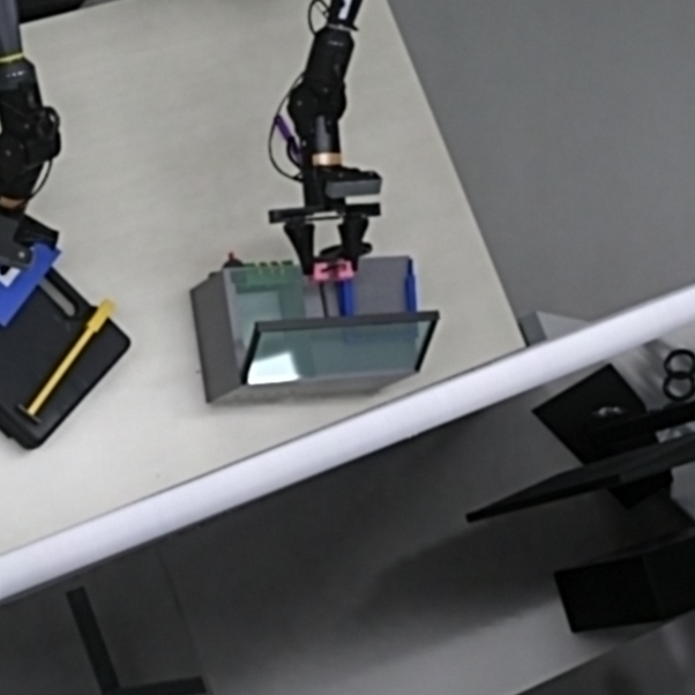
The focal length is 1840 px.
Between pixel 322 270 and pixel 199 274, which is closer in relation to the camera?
pixel 322 270

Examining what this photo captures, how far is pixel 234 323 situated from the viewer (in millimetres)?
2563

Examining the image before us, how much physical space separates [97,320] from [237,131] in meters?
0.424

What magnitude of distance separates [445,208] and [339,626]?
69.1 cm

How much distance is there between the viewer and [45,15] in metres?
3.139

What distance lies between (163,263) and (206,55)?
340mm

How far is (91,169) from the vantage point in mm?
2652

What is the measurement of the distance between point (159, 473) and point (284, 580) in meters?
0.240

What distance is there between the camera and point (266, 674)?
102.41 inches

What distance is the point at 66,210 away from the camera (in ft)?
8.595

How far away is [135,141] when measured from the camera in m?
2.694

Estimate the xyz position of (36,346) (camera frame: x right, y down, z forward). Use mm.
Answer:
(-424, -1, 2492)

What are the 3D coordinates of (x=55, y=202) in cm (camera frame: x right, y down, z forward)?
(-41.6, -20.7, 261.5)

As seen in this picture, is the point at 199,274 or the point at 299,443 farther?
the point at 199,274

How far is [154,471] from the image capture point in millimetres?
2594

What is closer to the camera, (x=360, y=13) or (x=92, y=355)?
(x=92, y=355)

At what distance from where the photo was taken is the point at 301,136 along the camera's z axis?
98.95 inches

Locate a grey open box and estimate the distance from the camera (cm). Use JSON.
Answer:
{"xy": [278, 313], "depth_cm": 259.8}
